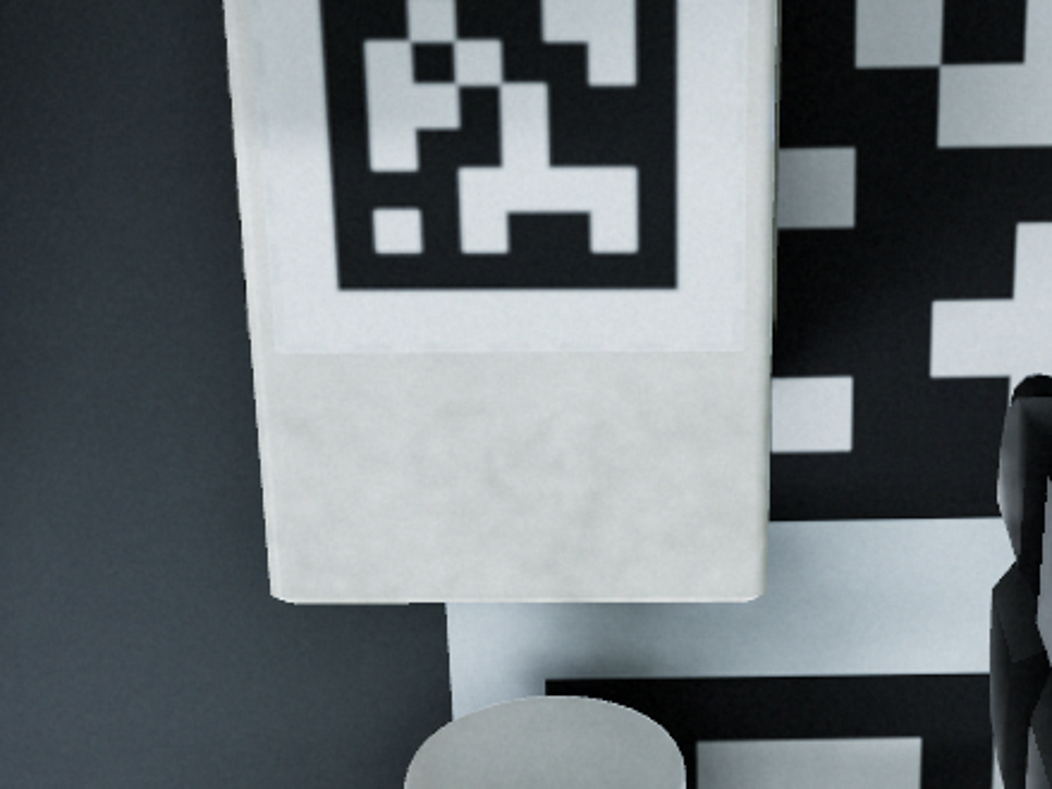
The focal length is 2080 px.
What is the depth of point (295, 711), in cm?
16.2
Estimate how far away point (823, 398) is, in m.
0.152
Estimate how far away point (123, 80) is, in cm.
14.4
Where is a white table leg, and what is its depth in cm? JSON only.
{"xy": [462, 60], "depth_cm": 11.3}
